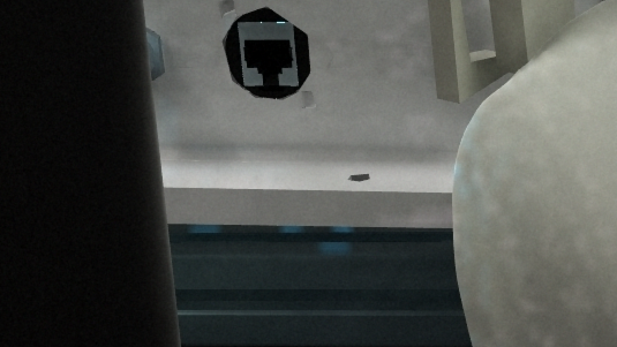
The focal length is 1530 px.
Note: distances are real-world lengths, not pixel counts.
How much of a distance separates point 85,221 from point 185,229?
0.24 m

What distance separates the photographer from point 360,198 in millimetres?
366

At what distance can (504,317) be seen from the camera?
251 millimetres

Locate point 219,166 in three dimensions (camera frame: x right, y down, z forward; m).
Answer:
(-0.022, -0.002, 0.393)

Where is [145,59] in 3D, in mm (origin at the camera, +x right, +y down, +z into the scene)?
(-19, -13, 182)

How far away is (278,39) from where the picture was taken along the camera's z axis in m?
0.39

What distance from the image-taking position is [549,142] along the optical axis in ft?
0.82

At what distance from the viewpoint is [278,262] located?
1.270 feet

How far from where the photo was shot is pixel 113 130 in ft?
0.58

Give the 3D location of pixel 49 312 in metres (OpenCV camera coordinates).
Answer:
(-0.029, 0.016, 0.176)

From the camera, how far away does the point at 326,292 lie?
396 mm

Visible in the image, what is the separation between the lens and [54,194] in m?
0.17

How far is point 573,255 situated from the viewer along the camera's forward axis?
0.24m
